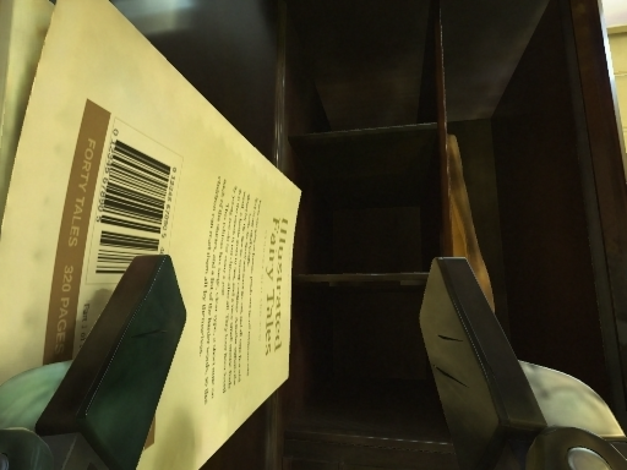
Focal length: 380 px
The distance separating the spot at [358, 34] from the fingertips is 36cm.
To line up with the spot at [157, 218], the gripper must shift left.
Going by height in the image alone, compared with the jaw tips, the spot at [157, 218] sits higher.
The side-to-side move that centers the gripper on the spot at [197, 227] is 4cm left.
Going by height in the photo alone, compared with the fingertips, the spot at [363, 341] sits lower.
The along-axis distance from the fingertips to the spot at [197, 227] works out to 4cm.
